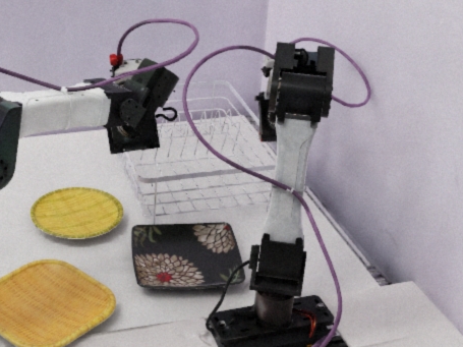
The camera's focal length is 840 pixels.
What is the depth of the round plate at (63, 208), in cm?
161.7
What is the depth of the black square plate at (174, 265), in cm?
152.4
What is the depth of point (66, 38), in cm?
186.7
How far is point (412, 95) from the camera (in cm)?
145.1
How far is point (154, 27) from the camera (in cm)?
191.3
